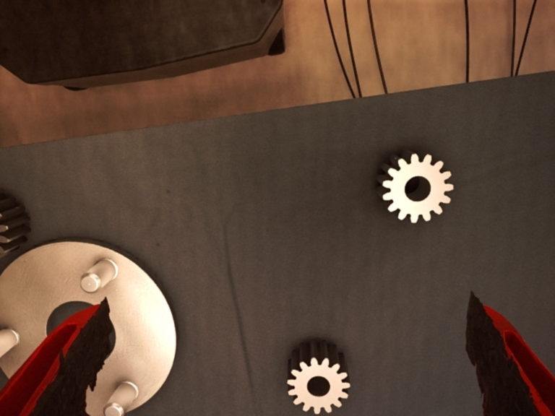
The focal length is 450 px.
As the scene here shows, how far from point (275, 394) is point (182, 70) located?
2.717 feet

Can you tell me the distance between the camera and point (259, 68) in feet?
3.747

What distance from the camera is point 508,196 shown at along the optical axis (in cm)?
29.0

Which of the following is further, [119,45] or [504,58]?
[504,58]

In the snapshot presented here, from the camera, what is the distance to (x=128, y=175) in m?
0.299

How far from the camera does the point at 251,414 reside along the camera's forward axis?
33.4 cm

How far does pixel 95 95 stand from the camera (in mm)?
1177

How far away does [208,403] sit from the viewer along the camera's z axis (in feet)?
1.095

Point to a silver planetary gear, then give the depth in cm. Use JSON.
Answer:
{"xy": [426, 172], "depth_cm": 26.4}

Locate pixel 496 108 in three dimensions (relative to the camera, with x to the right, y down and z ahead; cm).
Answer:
(13.7, -6.2, 27.9)

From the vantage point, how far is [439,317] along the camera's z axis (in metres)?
0.310

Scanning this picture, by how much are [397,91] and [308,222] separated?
3.070 feet

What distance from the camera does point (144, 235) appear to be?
30.8 centimetres

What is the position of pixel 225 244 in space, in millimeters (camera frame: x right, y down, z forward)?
(-35, 25, 306)

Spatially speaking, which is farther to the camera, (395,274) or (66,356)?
(395,274)

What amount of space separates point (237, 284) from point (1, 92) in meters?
1.182

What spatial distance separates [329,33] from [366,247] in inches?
36.95

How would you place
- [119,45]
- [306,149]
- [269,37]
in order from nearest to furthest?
[306,149], [119,45], [269,37]
